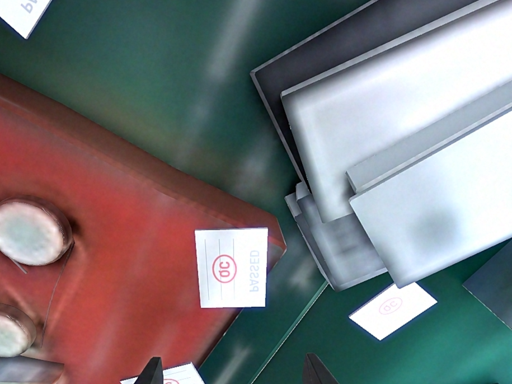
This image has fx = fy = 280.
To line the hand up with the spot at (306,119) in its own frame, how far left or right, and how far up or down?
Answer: The in-plane displacement from the gripper axis to the spot at (306,119) amounts to 0.028 meters right and 0.082 meters up.
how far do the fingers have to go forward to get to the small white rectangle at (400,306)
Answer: 0.070 meters along the approach axis.
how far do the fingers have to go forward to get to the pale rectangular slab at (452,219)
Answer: 0.032 meters along the approach axis.
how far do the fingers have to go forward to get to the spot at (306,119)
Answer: 0.037 meters along the approach axis.
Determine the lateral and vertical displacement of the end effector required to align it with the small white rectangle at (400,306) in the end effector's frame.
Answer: Move the gripper 0.112 meters right and 0.043 meters down.
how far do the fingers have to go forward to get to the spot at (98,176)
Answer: 0.042 meters along the approach axis.
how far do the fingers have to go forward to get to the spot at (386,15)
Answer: 0.049 meters along the approach axis.
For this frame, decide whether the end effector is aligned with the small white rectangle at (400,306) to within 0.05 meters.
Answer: No
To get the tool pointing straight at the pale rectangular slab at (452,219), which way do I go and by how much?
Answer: 0.091 meters right and 0.043 meters up, roughly.
